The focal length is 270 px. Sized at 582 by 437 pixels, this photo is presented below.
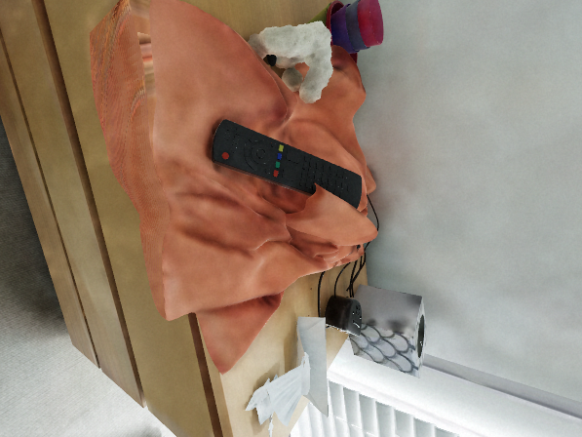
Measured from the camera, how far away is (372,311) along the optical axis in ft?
1.998

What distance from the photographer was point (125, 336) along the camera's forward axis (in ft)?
1.580

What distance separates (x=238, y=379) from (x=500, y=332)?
57.3 cm

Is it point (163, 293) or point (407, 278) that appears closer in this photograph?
point (163, 293)

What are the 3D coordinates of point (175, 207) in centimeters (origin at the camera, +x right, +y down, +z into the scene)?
(-11.4, -1.2, 25.0)

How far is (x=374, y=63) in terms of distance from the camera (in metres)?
0.584

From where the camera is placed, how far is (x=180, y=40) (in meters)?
0.248

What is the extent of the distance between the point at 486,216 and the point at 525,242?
75 mm

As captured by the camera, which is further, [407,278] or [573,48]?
[407,278]

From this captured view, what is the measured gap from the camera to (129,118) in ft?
0.809

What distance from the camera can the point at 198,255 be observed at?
261mm

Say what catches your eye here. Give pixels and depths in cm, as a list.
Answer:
- dresser drawer (89, 258): 47.6 cm
- black electronic gadget (340, 318): 50.8 cm
- white paper wipe (312, 378): 44.6 cm

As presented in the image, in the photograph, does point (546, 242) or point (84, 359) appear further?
point (84, 359)

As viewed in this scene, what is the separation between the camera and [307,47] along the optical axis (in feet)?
1.089

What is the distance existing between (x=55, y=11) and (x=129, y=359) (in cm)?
57.7

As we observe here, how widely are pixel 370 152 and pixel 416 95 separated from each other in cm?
14.8

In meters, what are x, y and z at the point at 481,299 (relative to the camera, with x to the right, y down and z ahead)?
(0.392, 0.165, 0.631)

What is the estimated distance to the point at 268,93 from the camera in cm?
32.6
